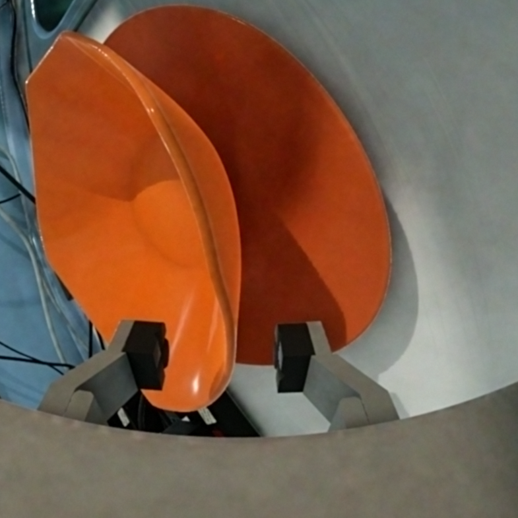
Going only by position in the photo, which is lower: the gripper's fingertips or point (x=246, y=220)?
the gripper's fingertips
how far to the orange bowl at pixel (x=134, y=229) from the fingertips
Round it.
14 cm
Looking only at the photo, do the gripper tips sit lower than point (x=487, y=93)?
yes
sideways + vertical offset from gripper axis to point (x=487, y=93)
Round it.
right 10 cm, then up 9 cm
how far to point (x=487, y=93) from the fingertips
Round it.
14 cm
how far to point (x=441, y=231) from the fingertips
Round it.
10 cm
